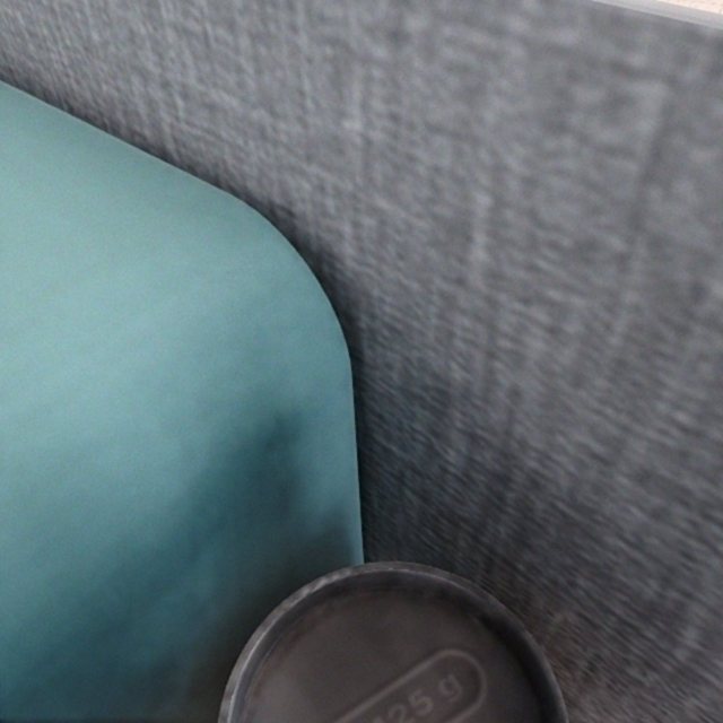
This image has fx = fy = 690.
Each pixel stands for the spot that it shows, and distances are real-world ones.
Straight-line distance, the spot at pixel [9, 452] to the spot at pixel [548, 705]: 10.7 cm.
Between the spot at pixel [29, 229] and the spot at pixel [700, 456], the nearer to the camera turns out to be the spot at pixel [700, 456].
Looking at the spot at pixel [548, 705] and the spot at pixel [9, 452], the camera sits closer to the spot at pixel [9, 452].
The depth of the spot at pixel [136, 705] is 13.4 cm.
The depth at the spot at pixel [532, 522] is 13.8 cm.
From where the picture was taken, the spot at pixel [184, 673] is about 14.4 cm away.
